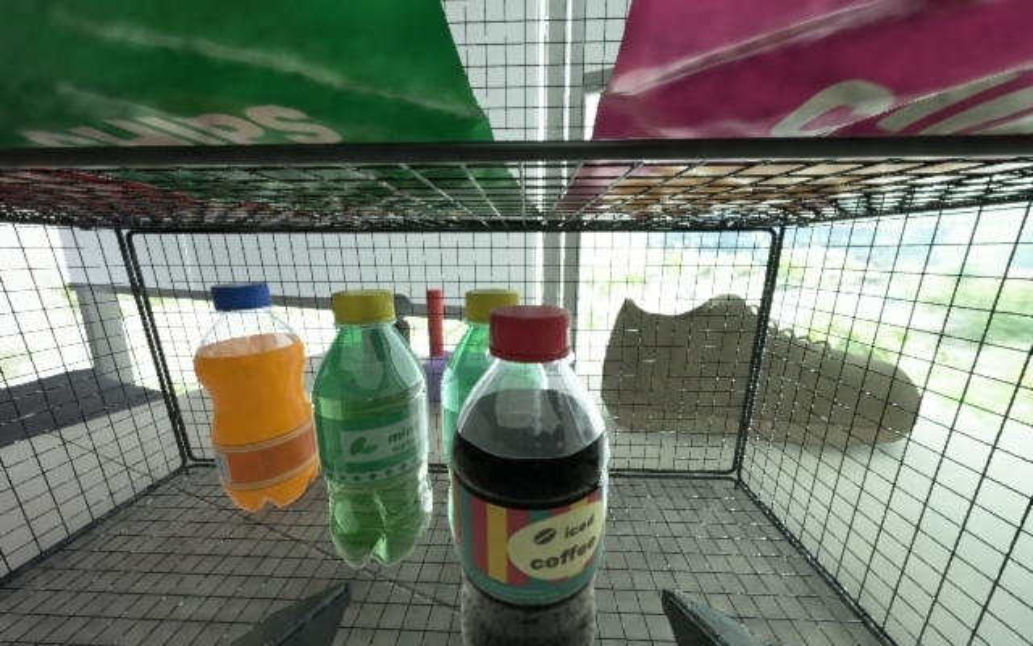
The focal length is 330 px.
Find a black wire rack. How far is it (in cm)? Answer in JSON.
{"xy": [541, 151], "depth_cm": 6.2}
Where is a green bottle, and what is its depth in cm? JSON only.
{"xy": [362, 415], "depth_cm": 17.2}
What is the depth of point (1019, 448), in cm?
35.0
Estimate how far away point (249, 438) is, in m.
0.226
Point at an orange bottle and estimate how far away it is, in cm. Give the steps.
Location: (283, 453)
Opposite edges: (244, 310), (266, 500)
Size in pixels = √((266 − 244)² + (500 − 310)²) = 191 px
Actual size ≈ 13.6 cm
Distance = focal length × actual size ÷ size in pixels = 330 × 13.6 ÷ 191 = 23.5 cm
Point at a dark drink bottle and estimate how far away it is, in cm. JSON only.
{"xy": [551, 507], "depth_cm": 10.9}
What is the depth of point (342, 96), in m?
0.067
